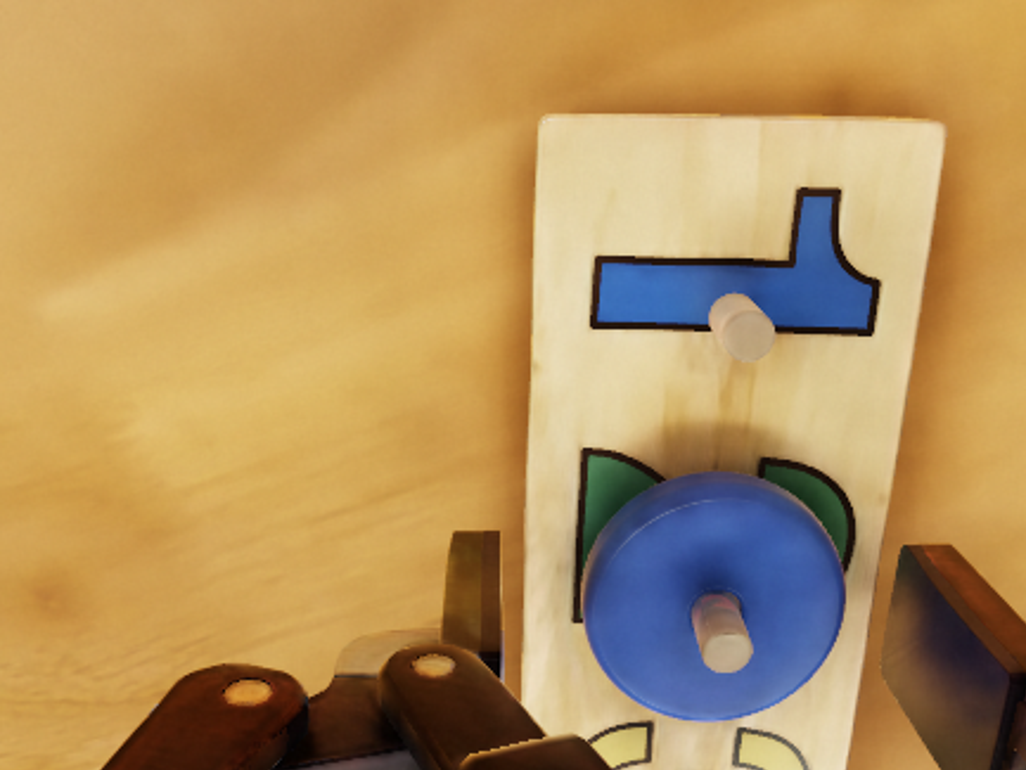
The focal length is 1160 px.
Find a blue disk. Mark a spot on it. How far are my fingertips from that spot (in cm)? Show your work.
Where the fingertips would meet: at (690, 589), depth: about 17.1 cm
Blue disk: at (776, 531), depth: about 16.2 cm
Ahead = object depth - fingertip depth = 16.2 - 17.1 = -0.9 cm
Right of the fingertips: about 1.1 cm
Down from the fingertips: about -0.8 cm
Distance = sqrt(ahead^2 + right^2 + down^2) = sqrt((-0.9)^2 + 1.1^2 + (-0.8)^2) = 1.6 cm
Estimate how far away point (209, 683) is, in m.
0.12
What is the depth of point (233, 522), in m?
0.18
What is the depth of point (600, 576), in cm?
16.5
